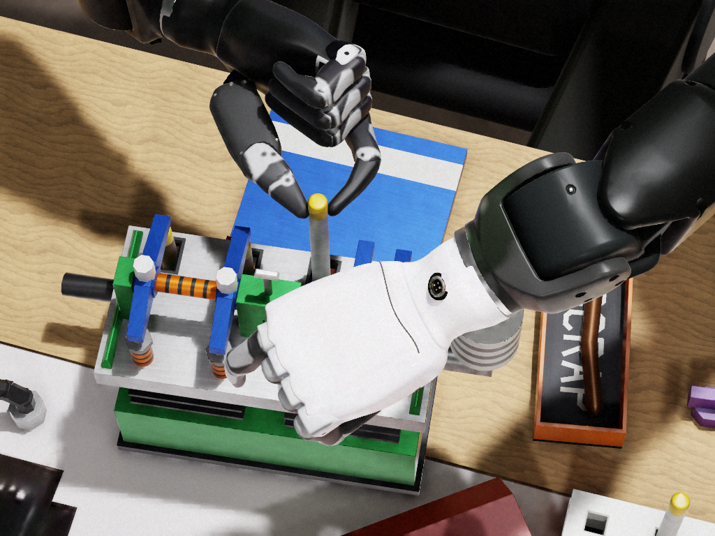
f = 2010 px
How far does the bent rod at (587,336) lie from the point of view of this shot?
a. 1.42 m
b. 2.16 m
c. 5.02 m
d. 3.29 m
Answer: a
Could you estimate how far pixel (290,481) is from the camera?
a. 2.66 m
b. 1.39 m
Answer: b
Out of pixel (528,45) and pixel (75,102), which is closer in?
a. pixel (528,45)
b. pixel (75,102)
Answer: b
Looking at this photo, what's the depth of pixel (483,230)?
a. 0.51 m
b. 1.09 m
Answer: b
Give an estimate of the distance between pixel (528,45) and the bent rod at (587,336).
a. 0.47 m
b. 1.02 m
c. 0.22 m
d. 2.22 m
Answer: a
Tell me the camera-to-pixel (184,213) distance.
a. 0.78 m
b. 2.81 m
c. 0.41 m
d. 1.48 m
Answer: d
